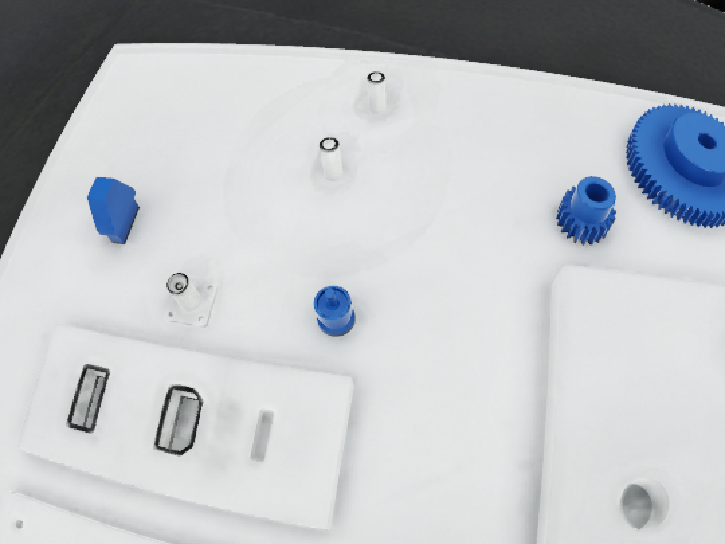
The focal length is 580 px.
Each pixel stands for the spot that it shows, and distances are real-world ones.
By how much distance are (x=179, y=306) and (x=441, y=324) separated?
0.096m

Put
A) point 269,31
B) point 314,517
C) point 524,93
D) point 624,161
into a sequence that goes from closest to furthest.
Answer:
1. point 314,517
2. point 624,161
3. point 524,93
4. point 269,31

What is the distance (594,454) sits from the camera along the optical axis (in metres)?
0.162

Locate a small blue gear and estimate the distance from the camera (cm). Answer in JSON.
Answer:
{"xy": [586, 214], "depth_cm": 19.9}

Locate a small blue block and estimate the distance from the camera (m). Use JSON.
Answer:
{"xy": [106, 203], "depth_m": 0.203}

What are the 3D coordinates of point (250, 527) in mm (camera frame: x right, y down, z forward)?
(-37, 81, 171)

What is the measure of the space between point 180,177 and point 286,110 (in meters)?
0.056

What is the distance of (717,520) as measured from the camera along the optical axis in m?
0.147

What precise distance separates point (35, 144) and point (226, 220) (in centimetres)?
13.0

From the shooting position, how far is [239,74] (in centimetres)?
26.4

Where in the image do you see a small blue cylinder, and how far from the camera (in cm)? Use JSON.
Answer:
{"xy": [339, 319], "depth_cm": 18.8}

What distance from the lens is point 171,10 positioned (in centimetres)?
30.5

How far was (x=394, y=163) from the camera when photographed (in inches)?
9.19

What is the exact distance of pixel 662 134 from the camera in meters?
0.222

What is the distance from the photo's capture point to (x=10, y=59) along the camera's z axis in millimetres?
300

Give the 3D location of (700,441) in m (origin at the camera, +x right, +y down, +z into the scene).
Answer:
(0.109, 0.056, 0.160)

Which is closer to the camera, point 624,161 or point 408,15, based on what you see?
point 624,161

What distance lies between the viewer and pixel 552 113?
0.796ft

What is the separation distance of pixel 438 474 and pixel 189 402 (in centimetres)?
8.9
